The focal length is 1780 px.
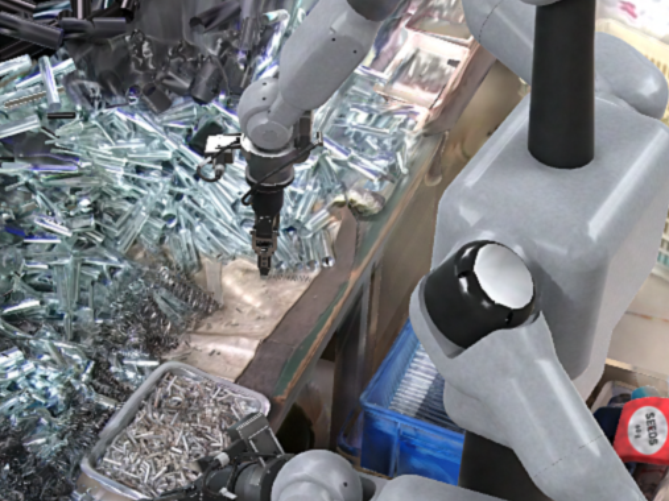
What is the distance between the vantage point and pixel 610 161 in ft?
6.394

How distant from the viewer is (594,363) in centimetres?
213.0

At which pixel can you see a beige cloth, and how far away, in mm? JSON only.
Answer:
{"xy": [238, 286], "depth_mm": 2697}

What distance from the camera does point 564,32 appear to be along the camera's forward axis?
1.861 metres

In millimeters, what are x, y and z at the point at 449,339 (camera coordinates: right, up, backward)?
(119, -92, -1841)

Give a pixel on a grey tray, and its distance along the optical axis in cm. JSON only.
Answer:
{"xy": [131, 406], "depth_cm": 244.2}

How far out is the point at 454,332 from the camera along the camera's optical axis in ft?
6.010

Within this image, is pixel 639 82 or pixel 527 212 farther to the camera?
pixel 639 82

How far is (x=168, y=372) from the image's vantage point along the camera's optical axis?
2505mm

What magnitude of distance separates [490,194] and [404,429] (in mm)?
938

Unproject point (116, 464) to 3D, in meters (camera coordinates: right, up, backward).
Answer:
(-0.291, -0.287, -2.376)

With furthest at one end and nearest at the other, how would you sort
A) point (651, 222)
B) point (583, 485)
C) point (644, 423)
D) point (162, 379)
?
point (644, 423)
point (162, 379)
point (651, 222)
point (583, 485)

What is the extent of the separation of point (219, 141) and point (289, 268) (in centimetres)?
26.9

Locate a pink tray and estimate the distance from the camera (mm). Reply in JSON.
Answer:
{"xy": [414, 66], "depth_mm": 3146}

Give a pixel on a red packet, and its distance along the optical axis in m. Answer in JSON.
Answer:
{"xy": [640, 430], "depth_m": 2.824}

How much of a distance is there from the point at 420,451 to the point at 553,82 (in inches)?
40.45

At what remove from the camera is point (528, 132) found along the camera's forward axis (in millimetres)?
1953

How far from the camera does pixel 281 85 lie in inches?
95.13

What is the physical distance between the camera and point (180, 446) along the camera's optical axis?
2416mm

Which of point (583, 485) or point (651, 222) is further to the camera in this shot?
point (651, 222)

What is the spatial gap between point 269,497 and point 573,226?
1.418ft
